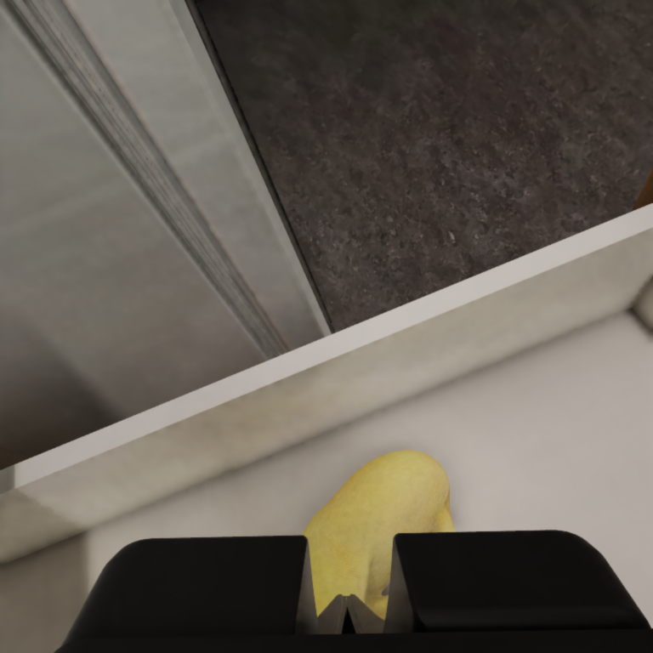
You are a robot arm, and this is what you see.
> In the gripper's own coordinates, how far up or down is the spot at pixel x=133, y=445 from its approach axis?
down: 0.4 in
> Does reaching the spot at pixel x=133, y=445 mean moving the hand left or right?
left
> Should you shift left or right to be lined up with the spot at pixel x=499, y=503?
right
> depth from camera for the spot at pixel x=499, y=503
10.7 in
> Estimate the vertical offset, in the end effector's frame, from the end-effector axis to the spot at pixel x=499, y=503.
down: 2.4 in
